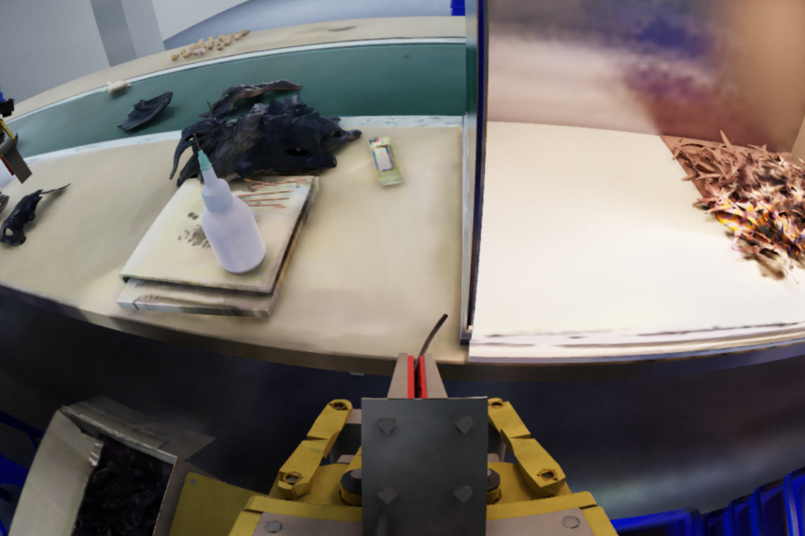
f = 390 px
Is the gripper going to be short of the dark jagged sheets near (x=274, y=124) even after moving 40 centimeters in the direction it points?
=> No
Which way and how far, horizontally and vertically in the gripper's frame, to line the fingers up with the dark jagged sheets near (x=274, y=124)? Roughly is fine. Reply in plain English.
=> Aligning the claw with the dark jagged sheets near (x=274, y=124) in the gripper's frame takes 15 centimeters left and 17 centimeters up.
